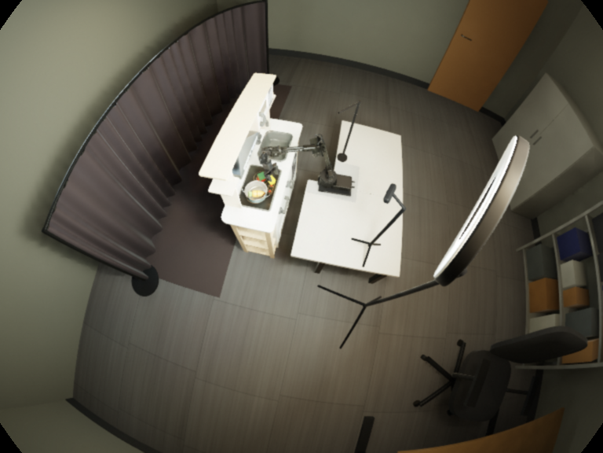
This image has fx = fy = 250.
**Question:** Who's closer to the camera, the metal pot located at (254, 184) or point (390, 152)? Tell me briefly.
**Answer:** The metal pot located at (254, 184) is closer.

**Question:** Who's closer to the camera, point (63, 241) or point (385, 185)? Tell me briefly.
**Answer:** Point (63, 241) is closer.

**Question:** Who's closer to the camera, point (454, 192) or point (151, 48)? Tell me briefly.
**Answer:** Point (151, 48) is closer.

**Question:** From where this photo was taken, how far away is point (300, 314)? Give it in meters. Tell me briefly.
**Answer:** It's 1.63 metres away.

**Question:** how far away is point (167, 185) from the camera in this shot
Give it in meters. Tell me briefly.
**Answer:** Approximately 1.77 metres.

